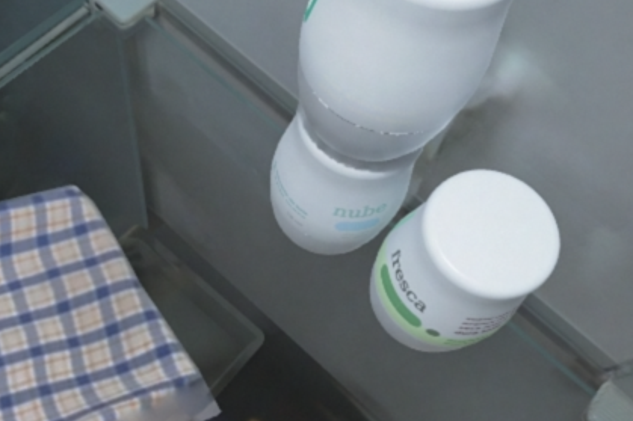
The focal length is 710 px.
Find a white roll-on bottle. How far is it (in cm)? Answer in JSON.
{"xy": [443, 276], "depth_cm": 22.8}
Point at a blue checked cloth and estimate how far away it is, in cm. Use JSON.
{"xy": [83, 390], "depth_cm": 27.5}
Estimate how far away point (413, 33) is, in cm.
16.9
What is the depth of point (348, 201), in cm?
25.2
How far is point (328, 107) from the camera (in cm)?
20.4
